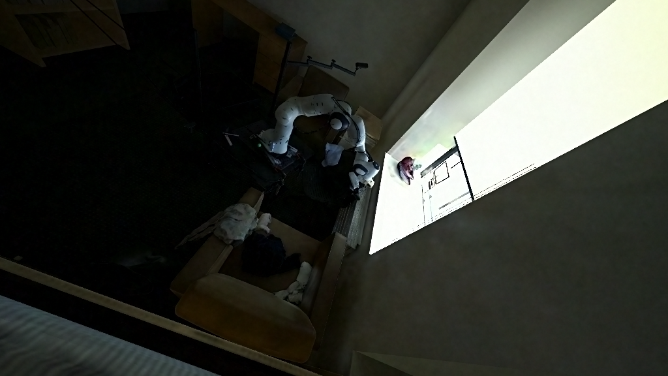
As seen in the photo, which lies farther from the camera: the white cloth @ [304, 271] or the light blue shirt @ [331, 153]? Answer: the light blue shirt
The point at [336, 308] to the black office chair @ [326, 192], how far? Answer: 0.97 m
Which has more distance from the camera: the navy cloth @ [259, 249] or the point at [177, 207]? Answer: the point at [177, 207]
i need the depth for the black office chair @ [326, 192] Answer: 1.91 m
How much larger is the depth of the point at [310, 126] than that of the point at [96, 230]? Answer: 1.03 m
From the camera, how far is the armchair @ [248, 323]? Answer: 0.79 m
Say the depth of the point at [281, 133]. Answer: 1.30 m
